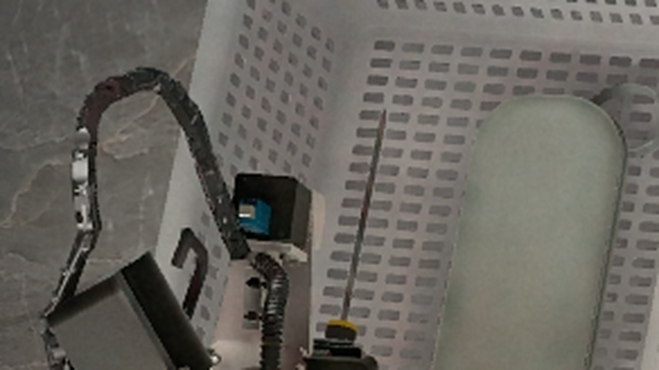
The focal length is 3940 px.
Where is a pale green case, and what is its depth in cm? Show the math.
Position in the image: (502, 341)
Edge pixels: (454, 243), (606, 286)
Apparent size = √((606 − 454)² + (286 − 243)²) = 158 px
Physical size ≈ 7.8 cm
Distance = focal length × physical size / apparent size = 3940 × 7.8 / 158 = 194.5 cm
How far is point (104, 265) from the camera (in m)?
2.069
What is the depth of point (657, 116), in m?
1.965
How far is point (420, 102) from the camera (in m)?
2.004
